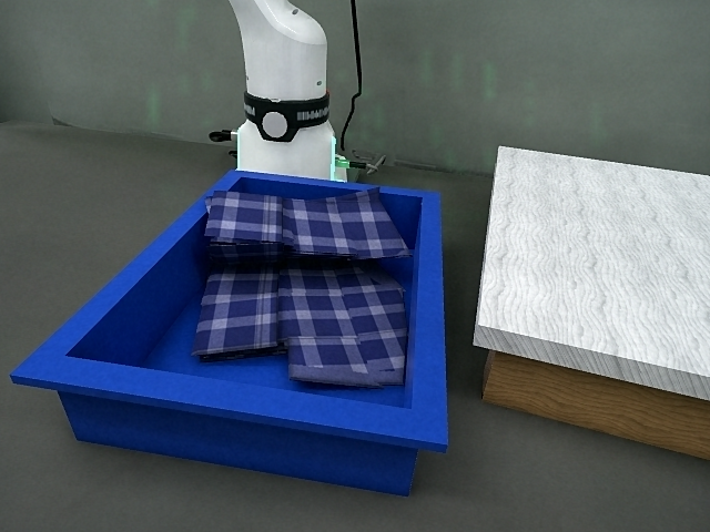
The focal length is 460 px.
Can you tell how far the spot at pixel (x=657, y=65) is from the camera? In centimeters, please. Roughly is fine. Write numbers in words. seventy-three centimetres
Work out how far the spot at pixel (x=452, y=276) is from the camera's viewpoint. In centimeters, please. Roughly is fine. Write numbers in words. fifty-seven centimetres
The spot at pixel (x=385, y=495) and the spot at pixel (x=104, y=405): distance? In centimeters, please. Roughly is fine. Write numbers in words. twenty centimetres
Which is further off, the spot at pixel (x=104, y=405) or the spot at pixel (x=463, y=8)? the spot at pixel (x=463, y=8)
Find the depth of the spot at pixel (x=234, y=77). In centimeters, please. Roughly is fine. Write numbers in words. eighty-six centimetres
